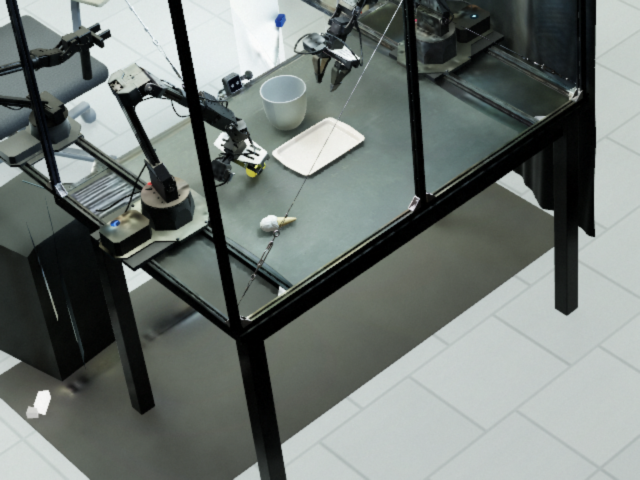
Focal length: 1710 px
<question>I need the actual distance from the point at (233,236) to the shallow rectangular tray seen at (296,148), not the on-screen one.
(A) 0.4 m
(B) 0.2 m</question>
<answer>(A) 0.4 m</answer>
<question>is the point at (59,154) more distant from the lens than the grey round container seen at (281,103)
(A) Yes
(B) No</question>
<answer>(A) Yes</answer>
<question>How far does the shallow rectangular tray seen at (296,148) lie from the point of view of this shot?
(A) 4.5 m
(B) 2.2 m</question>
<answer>(A) 4.5 m</answer>
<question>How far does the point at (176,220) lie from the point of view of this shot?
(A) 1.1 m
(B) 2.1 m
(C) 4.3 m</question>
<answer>(C) 4.3 m</answer>
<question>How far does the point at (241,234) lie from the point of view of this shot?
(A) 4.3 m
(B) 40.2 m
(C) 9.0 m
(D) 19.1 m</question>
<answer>(A) 4.3 m</answer>
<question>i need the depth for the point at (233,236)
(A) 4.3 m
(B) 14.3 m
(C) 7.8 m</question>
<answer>(A) 4.3 m</answer>
